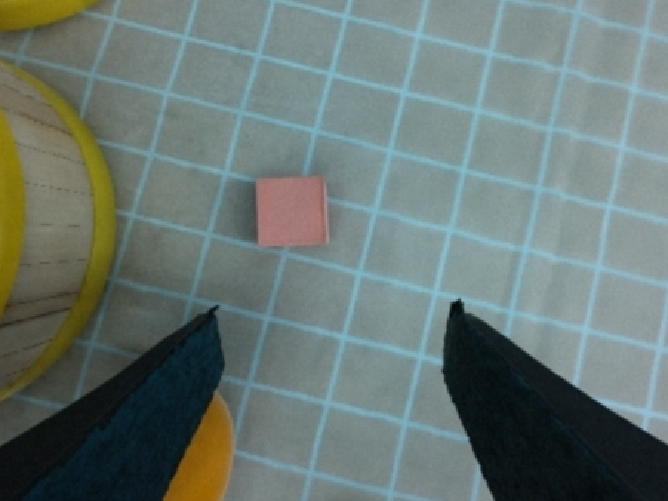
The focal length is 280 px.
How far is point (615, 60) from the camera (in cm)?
18.1
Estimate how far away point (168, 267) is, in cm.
17.0
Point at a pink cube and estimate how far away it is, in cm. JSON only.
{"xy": [299, 199], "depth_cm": 13.9}
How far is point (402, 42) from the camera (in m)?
0.180
